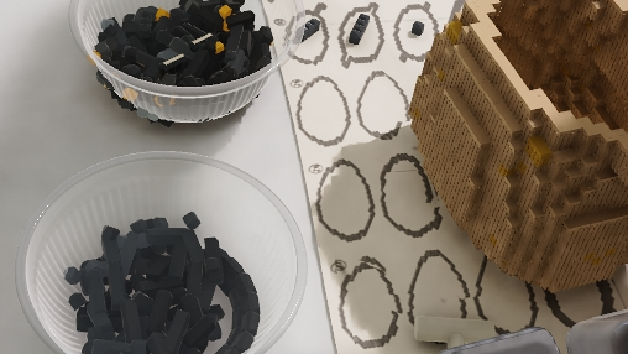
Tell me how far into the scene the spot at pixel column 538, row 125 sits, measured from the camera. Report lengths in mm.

560 millimetres

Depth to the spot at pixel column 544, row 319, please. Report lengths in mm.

622 millimetres

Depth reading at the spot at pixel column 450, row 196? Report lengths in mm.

632 millimetres

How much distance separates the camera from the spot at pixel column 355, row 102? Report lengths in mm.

722 millimetres

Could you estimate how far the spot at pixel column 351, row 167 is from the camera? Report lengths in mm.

684 millimetres

